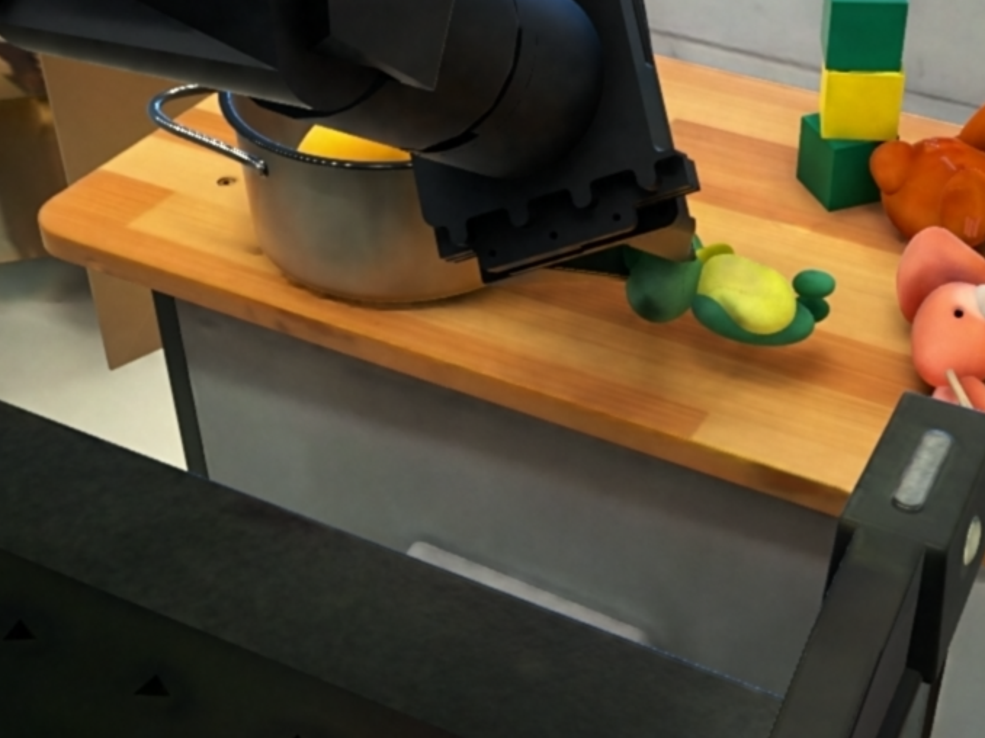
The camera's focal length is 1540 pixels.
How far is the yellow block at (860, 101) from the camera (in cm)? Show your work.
Real size ~ 3.3 cm
Edges: (819, 101), (902, 101)
Size in the image = 902 - 819 = 83 px
Distance = focal length * real size / size in the image = 1540 * 3.3 / 83 = 61.2 cm
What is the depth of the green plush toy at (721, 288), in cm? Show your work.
Real size ~ 7.0 cm
Edges: (626, 266), (829, 313)
Size in the image = sqrt((829 - 626)**2 + (313 - 266)**2) = 208 px
Distance = focal length * real size / size in the image = 1540 * 7.0 / 208 = 51.8 cm
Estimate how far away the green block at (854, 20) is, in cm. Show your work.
Real size ~ 3.3 cm
Edges: (822, 19), (906, 22)
Size in the image = sqrt((906 - 822)**2 + (22 - 19)**2) = 84 px
Distance = focal length * real size / size in the image = 1540 * 3.3 / 84 = 60.5 cm
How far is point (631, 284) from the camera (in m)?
0.517
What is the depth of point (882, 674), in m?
0.202
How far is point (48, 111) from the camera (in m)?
1.410
